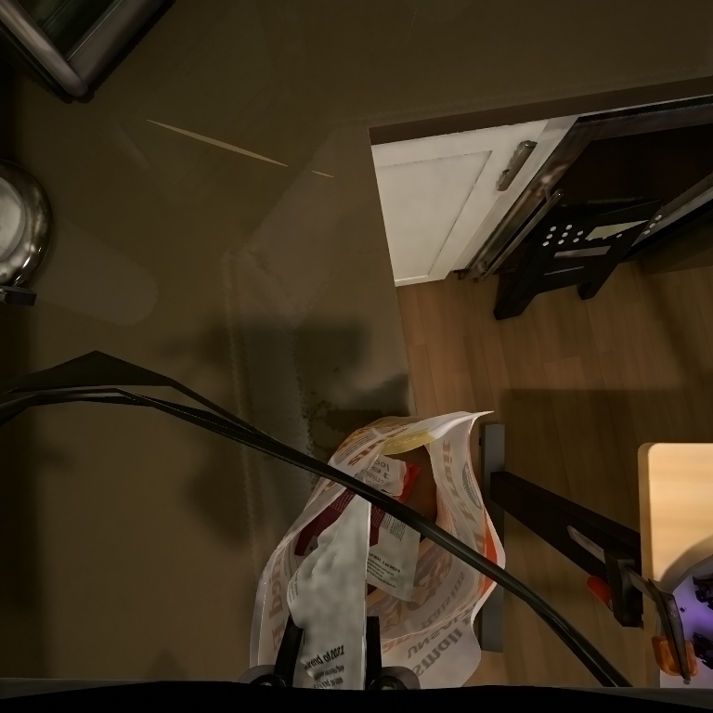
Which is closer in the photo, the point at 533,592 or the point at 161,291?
the point at 533,592

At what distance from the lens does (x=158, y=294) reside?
517 millimetres

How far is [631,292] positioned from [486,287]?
506 mm

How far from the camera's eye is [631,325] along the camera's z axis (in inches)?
56.26

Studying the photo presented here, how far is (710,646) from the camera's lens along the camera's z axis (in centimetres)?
44.6

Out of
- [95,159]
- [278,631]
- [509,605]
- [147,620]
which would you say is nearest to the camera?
[278,631]

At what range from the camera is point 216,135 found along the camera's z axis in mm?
543

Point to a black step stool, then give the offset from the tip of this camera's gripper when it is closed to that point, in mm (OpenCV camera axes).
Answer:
(568,253), offset (588, -394, 958)

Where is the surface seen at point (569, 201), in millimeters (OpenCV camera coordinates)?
(489, -355, 945)

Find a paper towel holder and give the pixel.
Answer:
[16,271]

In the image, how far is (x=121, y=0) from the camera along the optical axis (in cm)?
50.0

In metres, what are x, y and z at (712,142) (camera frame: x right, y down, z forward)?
(0.676, -0.407, 0.782)

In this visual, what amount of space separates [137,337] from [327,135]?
1.168 ft

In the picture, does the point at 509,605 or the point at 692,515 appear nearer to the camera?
the point at 692,515

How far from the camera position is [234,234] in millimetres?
526

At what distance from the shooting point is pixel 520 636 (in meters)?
1.31

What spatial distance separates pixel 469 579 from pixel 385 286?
0.33 meters

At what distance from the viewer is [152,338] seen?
0.51 meters

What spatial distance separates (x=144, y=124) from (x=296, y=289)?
305 millimetres
